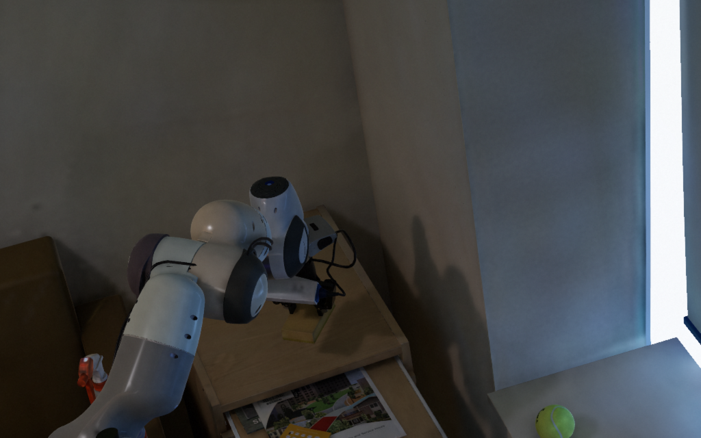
Prompt: So which is further, the spot at pixel x=509, y=23 or the spot at pixel x=442, y=415?
[A] the spot at pixel x=509, y=23
[B] the spot at pixel x=442, y=415
Response: B

Prompt: camera to the spot at pixel x=420, y=285 distance pls
[A] 5.63 m
[B] 3.58 m
Response: B

Prompt: Camera distance of the spot at pixel x=272, y=325?
[A] 5.32 m
[B] 3.48 m
Response: B

